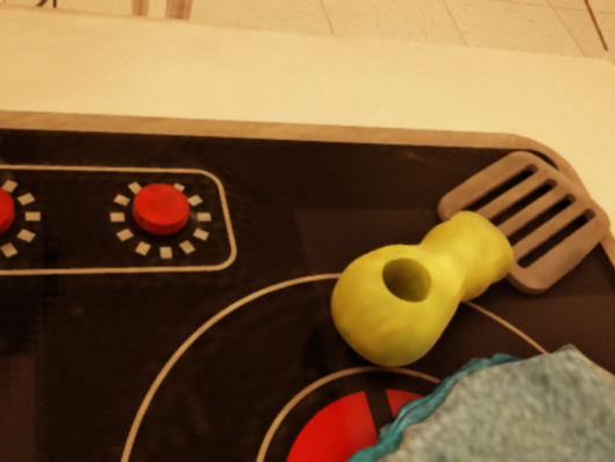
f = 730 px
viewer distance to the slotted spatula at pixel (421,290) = 14.5cm
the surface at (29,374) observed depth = 13.1cm
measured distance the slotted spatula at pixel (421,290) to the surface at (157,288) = 5.4cm
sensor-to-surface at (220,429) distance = 13.5cm
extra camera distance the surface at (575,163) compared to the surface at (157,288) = 7.3cm
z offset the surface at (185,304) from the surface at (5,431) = 2.6cm
